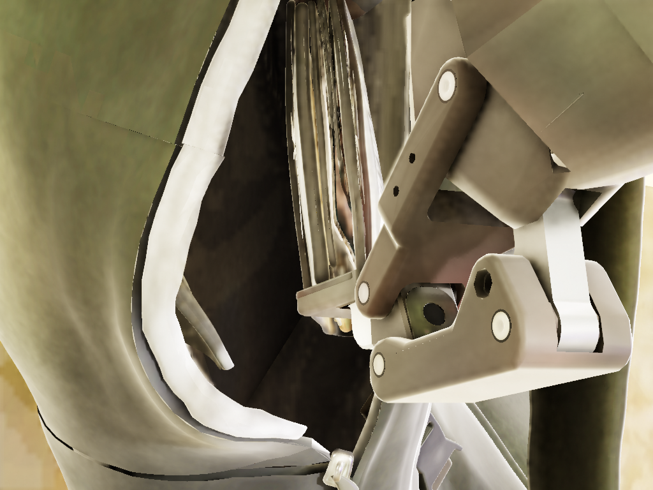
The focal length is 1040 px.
- pixel (101, 352) vs pixel (564, 291) farther: Pixel (101, 352).
- pixel (548, 348) farther than pixel (563, 14) by: 33 mm.
- farthest of pixel (198, 148) and pixel (474, 38): Pixel (198, 148).
- sensor-to-pixel (4, 298) distance: 342 mm.
